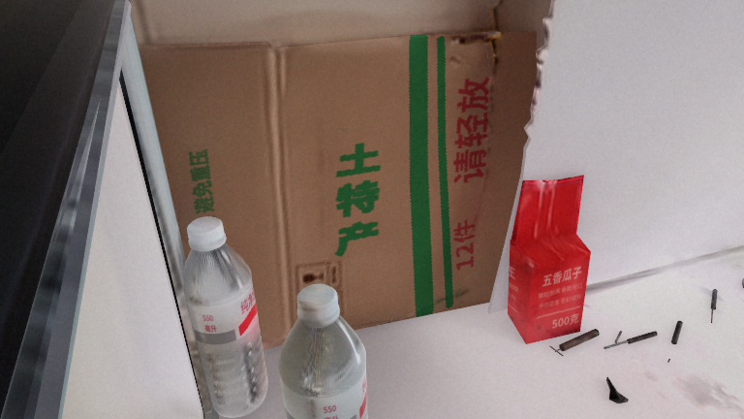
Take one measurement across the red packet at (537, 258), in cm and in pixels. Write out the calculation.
Physical size ≈ 8.9 cm
Opposite edges: (509, 257), (589, 260)
Apparent size = sqrt((589 - 509)^2 + (260 - 257)^2) = 80 px
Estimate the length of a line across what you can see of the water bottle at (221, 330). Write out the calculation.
Physical size ≈ 6.1 cm
Opposite edges: (195, 335), (258, 325)
Apparent size = sqrt((258 - 195)^2 + (335 - 325)^2) = 64 px
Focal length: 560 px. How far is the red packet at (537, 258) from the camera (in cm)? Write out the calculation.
Distance from the camera = focal length * physical size / apparent size = 560 * 8.9 / 80 = 62.3 cm
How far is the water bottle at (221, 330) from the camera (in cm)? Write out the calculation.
Distance from the camera = focal length * physical size / apparent size = 560 * 6.1 / 64 = 53.4 cm
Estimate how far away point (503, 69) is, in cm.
60.9
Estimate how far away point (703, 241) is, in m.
0.807
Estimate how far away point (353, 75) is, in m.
0.556
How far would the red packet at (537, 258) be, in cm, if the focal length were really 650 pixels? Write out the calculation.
Distance from the camera = focal length * physical size / apparent size = 650 * 8.9 / 80 = 72.3 cm
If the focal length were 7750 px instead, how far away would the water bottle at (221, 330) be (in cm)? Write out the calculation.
Distance from the camera = focal length * physical size / apparent size = 7750 * 6.1 / 64 = 738.7 cm
